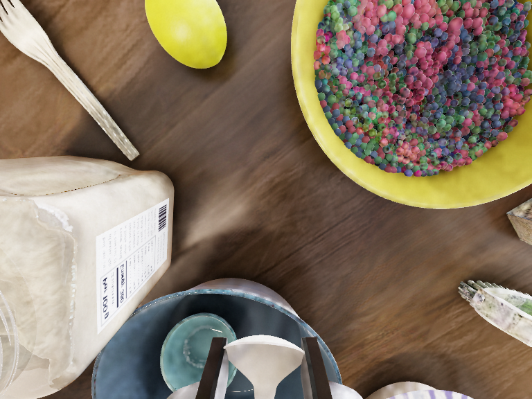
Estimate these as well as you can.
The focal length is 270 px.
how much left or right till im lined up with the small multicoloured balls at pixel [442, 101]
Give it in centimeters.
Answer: right by 11.7 cm
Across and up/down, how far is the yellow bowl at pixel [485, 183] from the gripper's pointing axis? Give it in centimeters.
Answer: right by 13.3 cm, then up by 7.6 cm
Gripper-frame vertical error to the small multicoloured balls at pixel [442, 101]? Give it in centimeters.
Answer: up by 12.8 cm
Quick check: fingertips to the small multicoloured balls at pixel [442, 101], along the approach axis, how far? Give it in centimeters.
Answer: 7.1 cm
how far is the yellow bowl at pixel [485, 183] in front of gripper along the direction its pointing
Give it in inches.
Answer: 1.8 in
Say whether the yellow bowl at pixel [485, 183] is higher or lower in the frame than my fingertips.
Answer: higher
